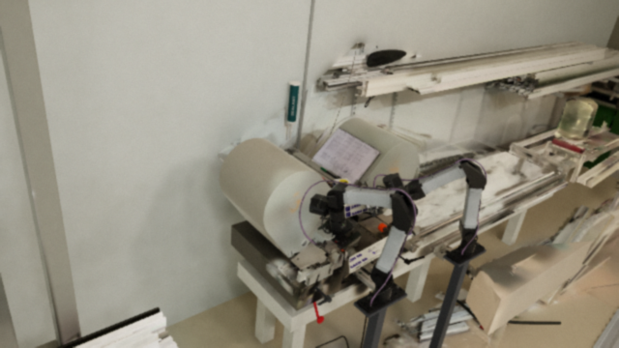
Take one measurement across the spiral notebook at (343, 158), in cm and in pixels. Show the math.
True size ~ 21.5 cm
Endpoints: (333, 174), (358, 138)
Size in the image = sqrt((358 - 333)**2 + (174 - 138)**2) = 44 px
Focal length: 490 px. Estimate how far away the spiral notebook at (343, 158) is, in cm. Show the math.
Distance = focal length * true size / size in the image = 490 * 21.5 / 44 = 239.4 cm
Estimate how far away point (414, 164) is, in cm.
240.2
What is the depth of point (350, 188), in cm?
170.0
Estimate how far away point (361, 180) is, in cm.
221.7
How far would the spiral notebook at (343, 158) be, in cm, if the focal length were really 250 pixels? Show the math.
Distance = focal length * true size / size in the image = 250 * 21.5 / 44 = 122.2 cm
